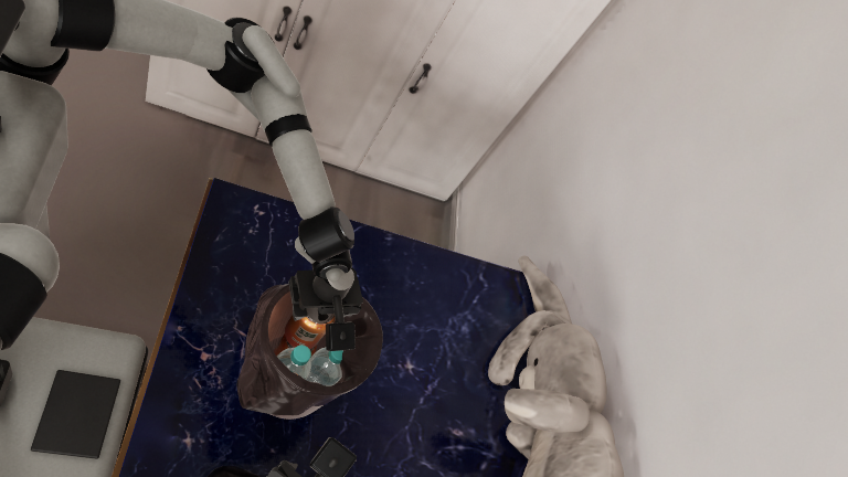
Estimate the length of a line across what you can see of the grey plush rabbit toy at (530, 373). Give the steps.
Physical size ≈ 24.1 cm
Endpoints: (491, 381), (602, 361)
Size in the image = √((602 − 491)² + (381 − 361)²) = 113 px
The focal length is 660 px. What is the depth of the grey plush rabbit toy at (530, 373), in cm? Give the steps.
Depth = focal length × physical size / size in the image = 660 × 24.1 / 113 = 140.8 cm
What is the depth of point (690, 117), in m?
1.431
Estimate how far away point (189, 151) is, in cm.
233.6
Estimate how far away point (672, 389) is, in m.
1.247
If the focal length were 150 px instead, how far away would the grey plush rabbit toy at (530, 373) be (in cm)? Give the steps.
Depth = focal length × physical size / size in the image = 150 × 24.1 / 113 = 32.0 cm
